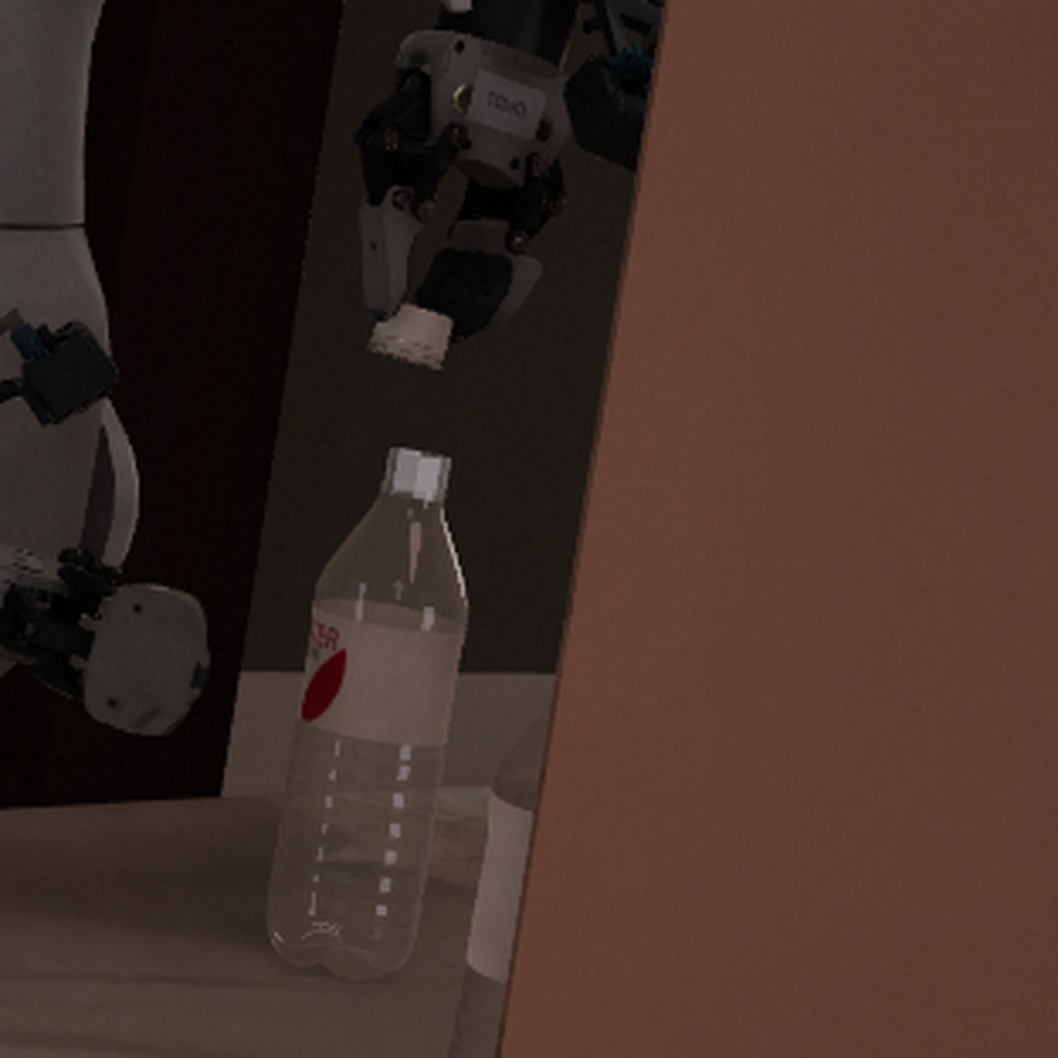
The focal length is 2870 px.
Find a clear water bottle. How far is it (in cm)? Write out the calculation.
Position in the image: (330, 808)
Endpoints: (333, 972), (415, 451)
Span in the image = sqrt((415 - 333)^2 + (972 - 451)^2) = 527 px
Actual span ≈ 22.3 cm
Distance = focal length * actual span / span in the image = 2870 * 22.3 / 527 = 121.4 cm
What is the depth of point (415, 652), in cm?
119.7
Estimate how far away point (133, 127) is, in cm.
311.9
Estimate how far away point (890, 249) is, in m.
0.774
